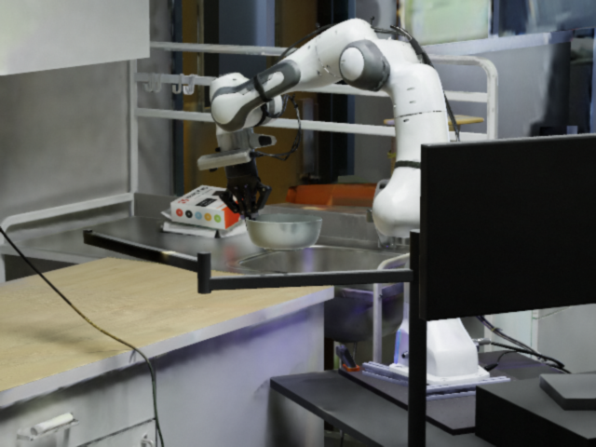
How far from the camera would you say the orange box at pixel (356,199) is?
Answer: roughly 539 cm
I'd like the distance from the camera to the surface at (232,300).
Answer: roughly 373 cm
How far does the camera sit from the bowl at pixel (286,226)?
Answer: roughly 393 cm
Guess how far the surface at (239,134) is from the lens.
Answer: roughly 399 cm
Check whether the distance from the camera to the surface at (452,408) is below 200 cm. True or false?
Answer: false
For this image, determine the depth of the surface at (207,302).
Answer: roughly 372 cm
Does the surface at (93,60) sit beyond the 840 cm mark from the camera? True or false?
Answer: false
